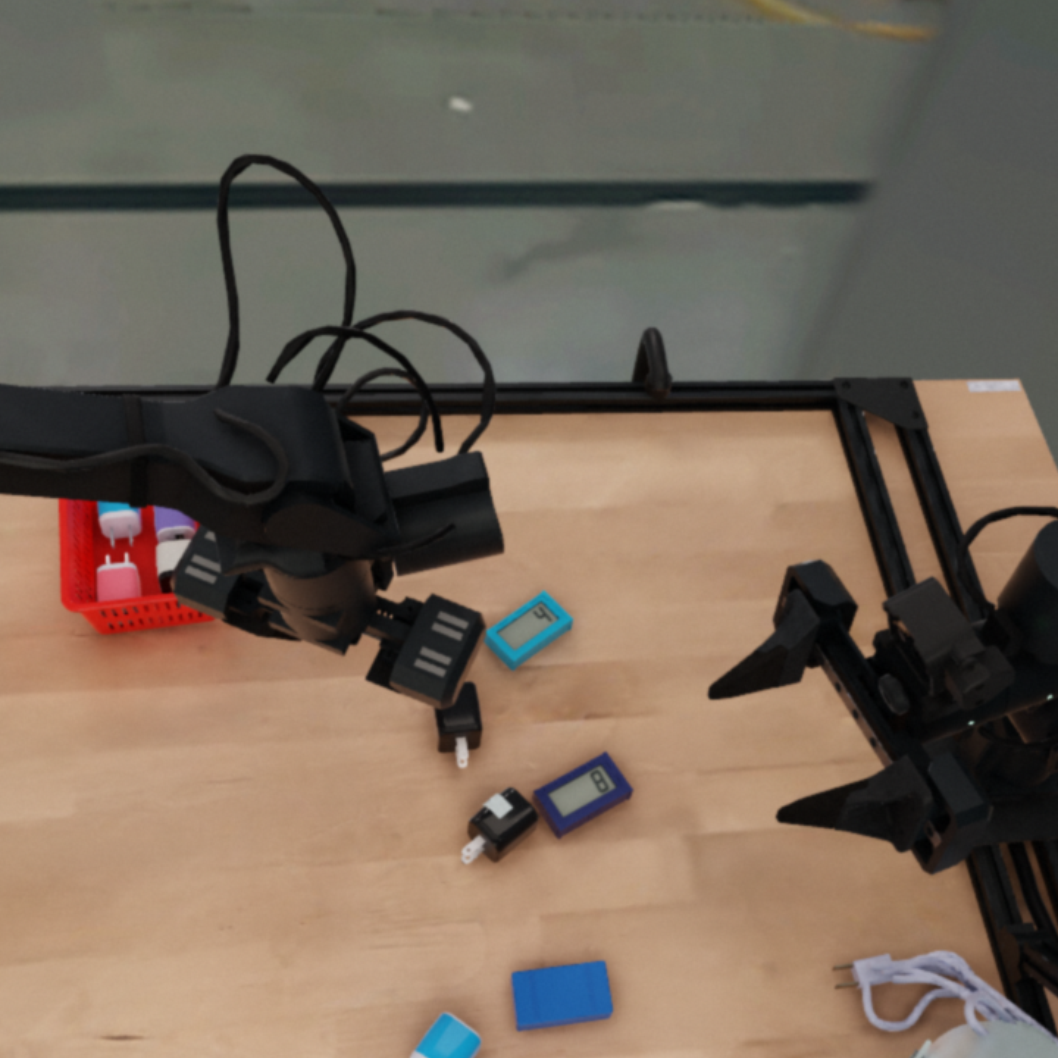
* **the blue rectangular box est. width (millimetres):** 35
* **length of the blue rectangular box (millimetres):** 61
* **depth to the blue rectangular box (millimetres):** 830
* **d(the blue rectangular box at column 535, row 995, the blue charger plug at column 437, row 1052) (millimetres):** 73
